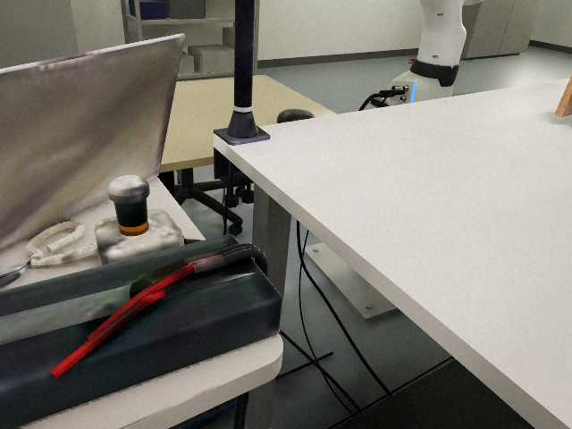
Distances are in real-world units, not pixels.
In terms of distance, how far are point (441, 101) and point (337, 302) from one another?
0.786m

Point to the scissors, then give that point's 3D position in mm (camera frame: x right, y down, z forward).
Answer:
(37, 258), at (-257, 46, 428)

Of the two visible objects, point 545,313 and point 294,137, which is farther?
point 294,137

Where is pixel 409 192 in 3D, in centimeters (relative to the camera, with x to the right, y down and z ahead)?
(16.0, -2.8, 56.0)

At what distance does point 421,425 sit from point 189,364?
2.834 ft

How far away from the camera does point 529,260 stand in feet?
1.477

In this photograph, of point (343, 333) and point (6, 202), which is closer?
point (6, 202)

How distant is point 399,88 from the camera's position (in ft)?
4.120

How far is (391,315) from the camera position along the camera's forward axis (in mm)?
1442

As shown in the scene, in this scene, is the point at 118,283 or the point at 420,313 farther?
the point at 420,313

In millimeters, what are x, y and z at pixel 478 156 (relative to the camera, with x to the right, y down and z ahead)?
(300, -90, 680)

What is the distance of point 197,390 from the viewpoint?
328 millimetres

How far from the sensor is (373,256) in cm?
43.4

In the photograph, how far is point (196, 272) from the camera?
0.362 metres

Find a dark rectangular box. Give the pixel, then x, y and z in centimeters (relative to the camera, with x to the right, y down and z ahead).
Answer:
(84, 351), at (-13.9, 9.5, 28.7)

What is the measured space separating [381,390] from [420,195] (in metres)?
0.821

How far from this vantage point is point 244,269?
0.388 m

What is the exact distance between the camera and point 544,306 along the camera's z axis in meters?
0.392

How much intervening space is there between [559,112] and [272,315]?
2.486 ft
